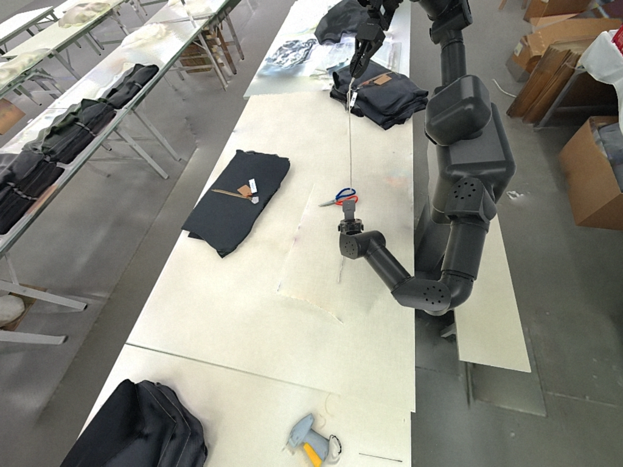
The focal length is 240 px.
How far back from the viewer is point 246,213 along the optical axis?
4.112 feet

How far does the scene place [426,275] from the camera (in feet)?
4.924

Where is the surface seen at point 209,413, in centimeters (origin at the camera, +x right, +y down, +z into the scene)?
(-36.6, 64.8, 87.9)

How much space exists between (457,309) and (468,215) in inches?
29.29

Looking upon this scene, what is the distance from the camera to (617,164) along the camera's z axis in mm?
1525

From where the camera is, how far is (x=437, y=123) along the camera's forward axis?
69.3cm

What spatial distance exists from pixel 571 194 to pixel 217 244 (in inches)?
97.91

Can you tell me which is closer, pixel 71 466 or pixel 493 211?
pixel 493 211

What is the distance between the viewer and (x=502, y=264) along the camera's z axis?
1268mm

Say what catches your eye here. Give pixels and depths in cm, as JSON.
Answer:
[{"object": "folded black garment", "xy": [146, 450], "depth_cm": 77.6}, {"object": "folded dark garment", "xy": [233, 198], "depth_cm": 132.0}, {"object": "grey tagging gun", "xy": [320, 443], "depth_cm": 76.7}]

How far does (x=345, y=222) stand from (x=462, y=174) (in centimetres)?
38.9

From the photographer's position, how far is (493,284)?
48.37 inches

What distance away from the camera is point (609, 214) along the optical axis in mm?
1572

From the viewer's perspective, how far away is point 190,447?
81.4 cm

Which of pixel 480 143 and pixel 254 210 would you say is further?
pixel 254 210

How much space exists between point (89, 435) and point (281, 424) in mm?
649

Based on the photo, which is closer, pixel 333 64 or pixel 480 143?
pixel 480 143

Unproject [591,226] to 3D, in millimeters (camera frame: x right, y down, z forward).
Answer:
(1936, -48, 1695)
